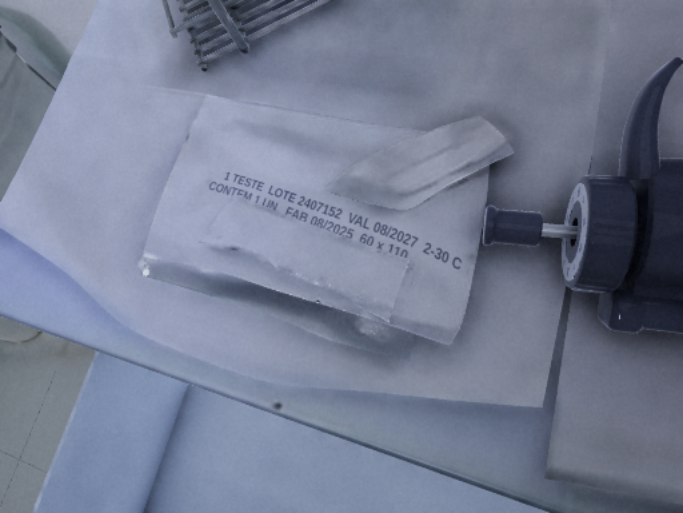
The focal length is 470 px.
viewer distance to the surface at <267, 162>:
15.4 centimeters
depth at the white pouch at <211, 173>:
15.8 centimeters
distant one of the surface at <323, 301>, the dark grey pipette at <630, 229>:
the surface at <323, 301>
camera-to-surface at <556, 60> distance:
14.6 centimeters
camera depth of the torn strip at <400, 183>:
13.9 centimeters
